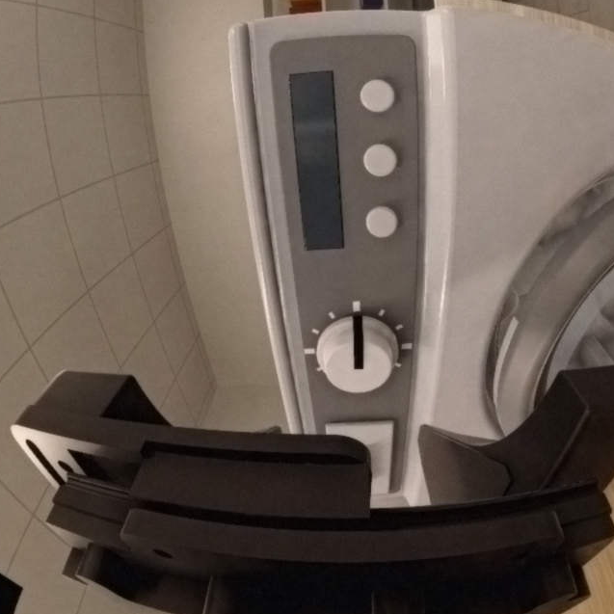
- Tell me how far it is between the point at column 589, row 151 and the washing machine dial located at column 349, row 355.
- 17.1 centimeters.
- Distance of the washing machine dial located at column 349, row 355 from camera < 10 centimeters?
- Nope.
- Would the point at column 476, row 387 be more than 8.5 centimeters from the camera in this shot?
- Yep.
